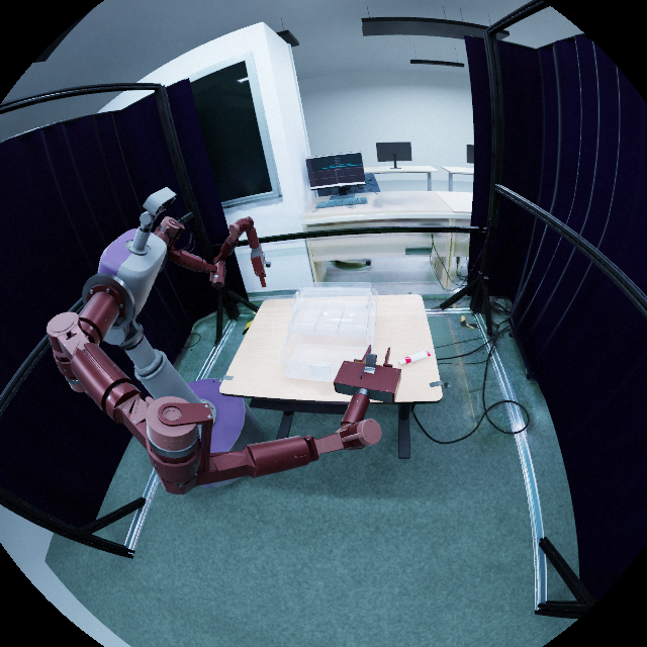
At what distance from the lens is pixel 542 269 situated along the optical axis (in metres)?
1.296

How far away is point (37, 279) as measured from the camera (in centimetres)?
83.5

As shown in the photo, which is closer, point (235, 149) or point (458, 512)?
point (458, 512)

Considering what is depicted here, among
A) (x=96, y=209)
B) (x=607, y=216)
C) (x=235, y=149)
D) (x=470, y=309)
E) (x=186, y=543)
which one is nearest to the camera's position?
(x=607, y=216)

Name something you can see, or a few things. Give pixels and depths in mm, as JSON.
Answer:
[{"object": "clear plastic organizer box", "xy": [333, 328], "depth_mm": 939}]

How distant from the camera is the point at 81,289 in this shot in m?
1.154

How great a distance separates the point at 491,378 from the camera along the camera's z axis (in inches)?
57.01

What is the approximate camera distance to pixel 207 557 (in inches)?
34.41

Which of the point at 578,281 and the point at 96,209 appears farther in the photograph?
the point at 96,209

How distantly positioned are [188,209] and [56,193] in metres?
0.966

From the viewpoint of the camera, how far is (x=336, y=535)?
95.3 cm

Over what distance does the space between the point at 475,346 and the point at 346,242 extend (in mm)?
1266

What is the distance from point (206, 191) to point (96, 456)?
1.972m

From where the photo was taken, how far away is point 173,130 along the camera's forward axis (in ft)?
4.221

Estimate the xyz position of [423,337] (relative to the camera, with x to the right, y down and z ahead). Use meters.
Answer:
(0.389, 0.053, 1.003)

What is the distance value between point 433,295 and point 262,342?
5.370 ft

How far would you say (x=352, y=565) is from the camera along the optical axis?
0.827 metres

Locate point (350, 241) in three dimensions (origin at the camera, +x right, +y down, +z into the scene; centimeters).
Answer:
(21.4, -65.7, 207.1)
